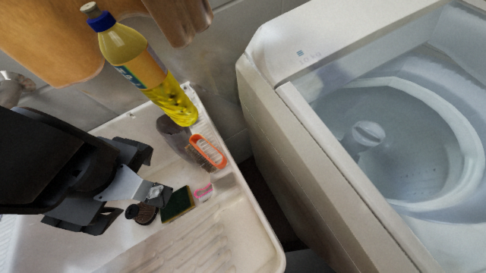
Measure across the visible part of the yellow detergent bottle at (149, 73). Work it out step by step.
True span ≈ 6.0 cm
Endpoints: (136, 87), (162, 61)
Span in the image = √((162 - 136)² + (87 - 61)²) = 37 px
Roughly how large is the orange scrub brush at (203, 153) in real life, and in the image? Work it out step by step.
True span ≈ 9.5 cm
Endpoints: (189, 140), (221, 169)
Span in the image = √((221 - 189)² + (169 - 140)²) = 43 px
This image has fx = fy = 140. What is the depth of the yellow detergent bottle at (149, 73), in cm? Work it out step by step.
Distance = focal length × true span / span in the image = 140 × 6.0 / 37 = 22.7 cm
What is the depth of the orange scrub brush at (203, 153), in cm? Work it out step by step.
Distance = focal length × true span / span in the image = 140 × 9.5 / 43 = 30.9 cm
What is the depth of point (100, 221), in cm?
18.8
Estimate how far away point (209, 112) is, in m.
0.559
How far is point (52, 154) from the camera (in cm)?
11.6
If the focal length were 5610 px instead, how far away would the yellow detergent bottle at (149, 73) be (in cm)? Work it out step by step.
Distance = focal length × true span / span in the image = 5610 × 6.0 / 37 = 909.7 cm
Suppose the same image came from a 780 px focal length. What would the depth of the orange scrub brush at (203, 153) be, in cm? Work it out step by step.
Distance = focal length × true span / span in the image = 780 × 9.5 / 43 = 172.3 cm
